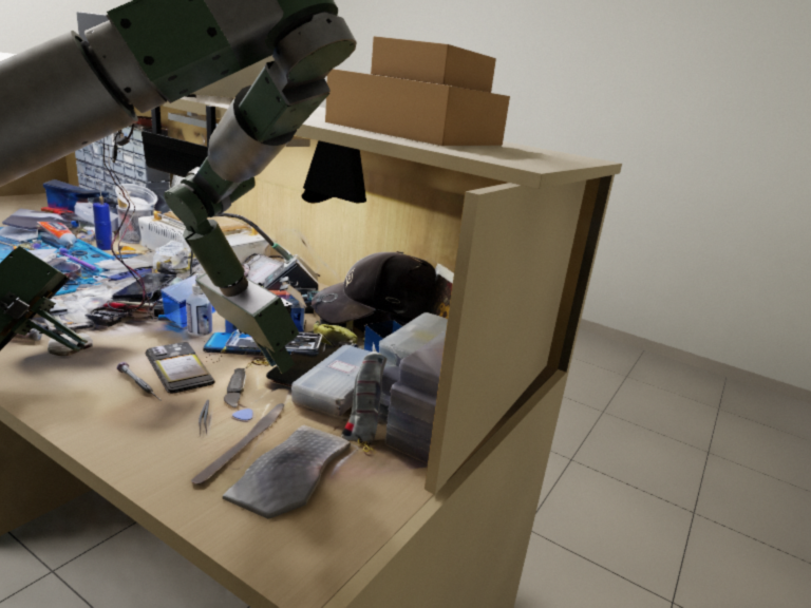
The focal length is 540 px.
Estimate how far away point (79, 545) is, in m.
1.489
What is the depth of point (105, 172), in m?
1.665
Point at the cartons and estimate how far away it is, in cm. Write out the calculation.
Position in the image: (442, 101)
Edge pixels: (410, 139), (425, 42)
Span in pixels = √((425 - 410)² + (139 - 42)²) = 98 px
True span ≈ 15.2 cm
Distance from the camera = focal length · true span / span in pixels = 540 · 15.2 / 98 = 83.8 cm
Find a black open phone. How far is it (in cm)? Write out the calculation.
Position in the image: (185, 375)
Edge pixels: (159, 378), (197, 356)
Span in pixels = √((197 - 159)² + (378 - 356)²) = 44 px
True span ≈ 8.1 cm
Distance from the camera = focal length · true span / span in pixels = 540 · 8.1 / 44 = 99.4 cm
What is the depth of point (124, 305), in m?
1.095
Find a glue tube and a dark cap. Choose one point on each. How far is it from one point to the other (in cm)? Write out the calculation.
Glue tube: pixel (360, 421), depth ≈ 85.4 cm
Dark cap: pixel (378, 291), depth ≈ 114.5 cm
Gap in the image plane ≈ 21.2 cm
Depth gap = 114.5 - 85.4 = 29.1 cm
Distance = √(gap in the image plane² + depth gap²) = √(21.2² + 29.1²) = 36.0 cm
